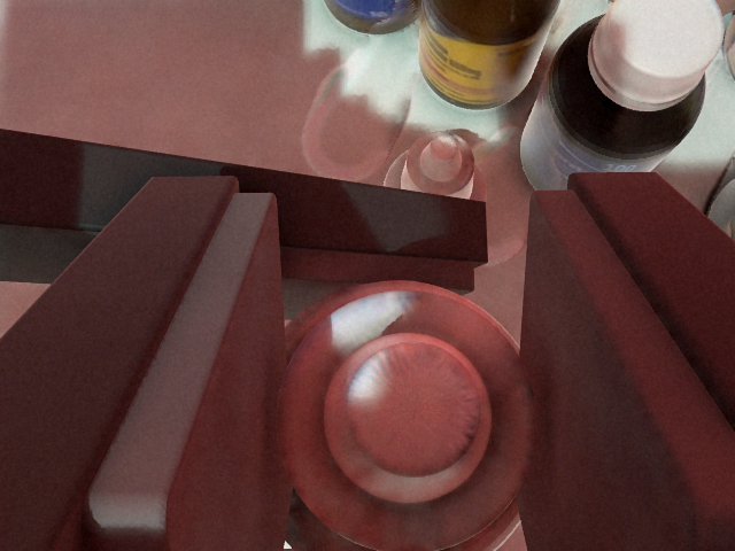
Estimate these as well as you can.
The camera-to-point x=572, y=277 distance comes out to five centimetres.
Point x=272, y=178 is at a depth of eight centimetres.
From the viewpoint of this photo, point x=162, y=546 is three centimetres away.
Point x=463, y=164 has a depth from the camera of twenty-one centimetres.
